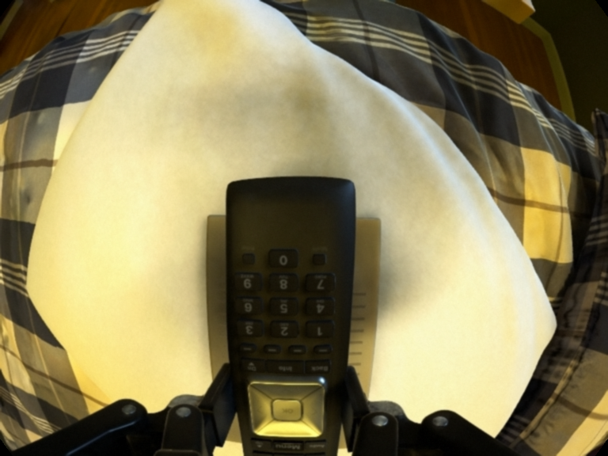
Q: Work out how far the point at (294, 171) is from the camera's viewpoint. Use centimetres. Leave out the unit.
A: 15.4
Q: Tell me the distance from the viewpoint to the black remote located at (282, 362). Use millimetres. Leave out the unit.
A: 89
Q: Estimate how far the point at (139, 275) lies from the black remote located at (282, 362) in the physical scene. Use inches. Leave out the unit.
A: 4.9
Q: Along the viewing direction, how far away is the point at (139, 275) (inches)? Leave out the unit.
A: 5.9
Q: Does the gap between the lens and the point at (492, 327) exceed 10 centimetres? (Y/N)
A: Y
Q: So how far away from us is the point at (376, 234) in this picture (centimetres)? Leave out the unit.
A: 14.5
